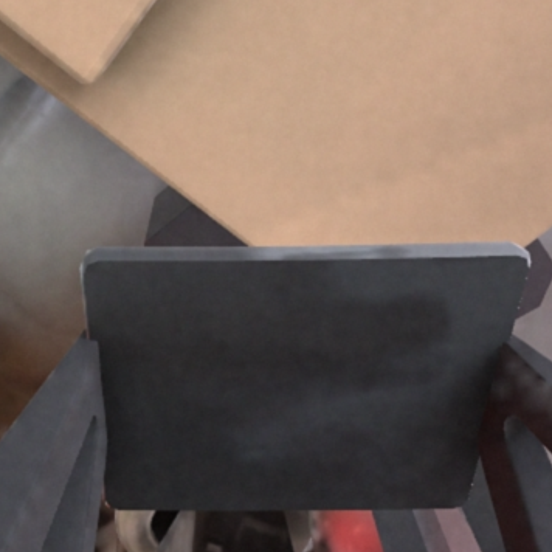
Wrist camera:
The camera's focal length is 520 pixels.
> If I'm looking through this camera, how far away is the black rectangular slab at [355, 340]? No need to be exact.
9 centimeters.
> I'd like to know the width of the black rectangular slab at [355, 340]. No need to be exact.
7 centimeters.
